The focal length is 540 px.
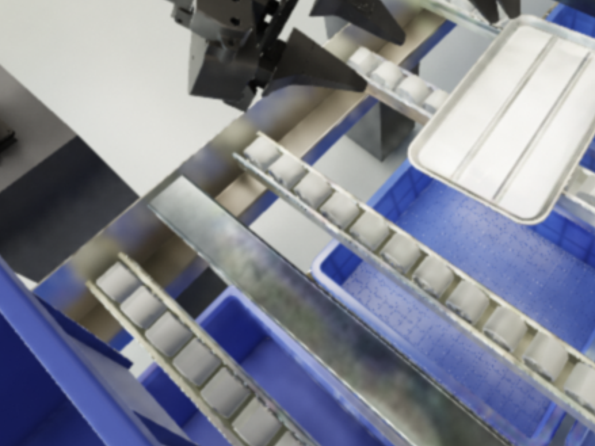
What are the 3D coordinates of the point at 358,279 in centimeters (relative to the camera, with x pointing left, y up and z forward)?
(-13.0, -10.2, 109.2)

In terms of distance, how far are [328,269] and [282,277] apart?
21.84 inches

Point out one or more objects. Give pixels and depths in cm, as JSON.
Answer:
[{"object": "silver tray", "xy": [511, 105], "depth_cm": 52.0}]

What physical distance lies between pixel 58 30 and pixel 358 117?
4.502 feet

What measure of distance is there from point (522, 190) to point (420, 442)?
226mm

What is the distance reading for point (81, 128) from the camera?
62.54 inches

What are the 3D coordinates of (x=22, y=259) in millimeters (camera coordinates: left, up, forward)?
(281, -27, 710)

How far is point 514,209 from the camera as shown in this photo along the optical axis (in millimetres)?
471

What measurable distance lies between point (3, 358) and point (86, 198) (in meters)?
0.296

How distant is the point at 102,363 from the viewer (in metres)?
0.449

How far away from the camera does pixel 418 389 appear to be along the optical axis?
418 millimetres

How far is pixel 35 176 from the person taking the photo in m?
0.633

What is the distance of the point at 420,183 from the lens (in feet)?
3.655

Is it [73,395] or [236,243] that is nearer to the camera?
[73,395]

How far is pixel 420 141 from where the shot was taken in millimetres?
525

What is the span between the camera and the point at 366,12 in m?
0.351
